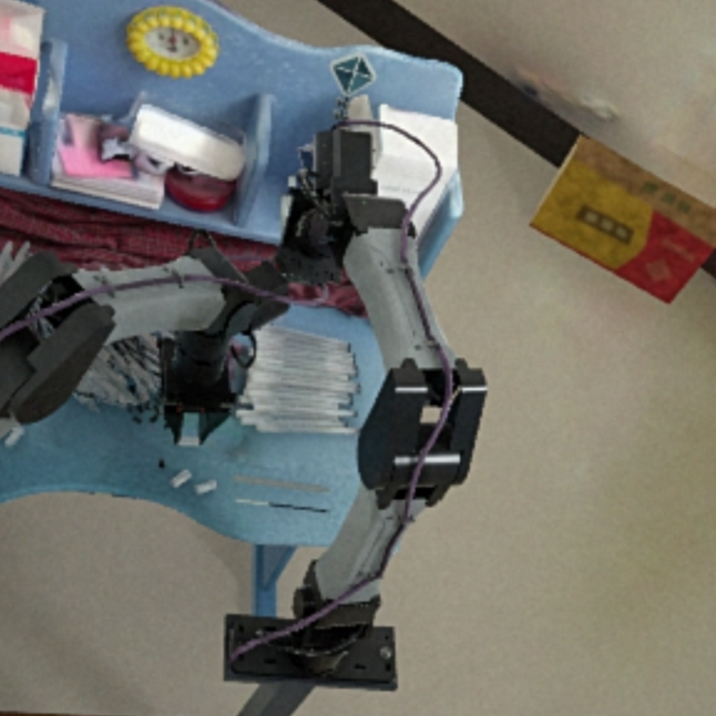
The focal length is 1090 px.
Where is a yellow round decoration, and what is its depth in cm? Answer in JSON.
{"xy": [182, 55], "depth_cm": 128.9}
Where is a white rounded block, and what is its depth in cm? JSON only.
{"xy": [202, 157], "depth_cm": 135.1}
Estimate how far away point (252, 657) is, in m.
1.265
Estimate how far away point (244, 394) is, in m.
1.450
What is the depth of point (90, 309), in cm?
94.2
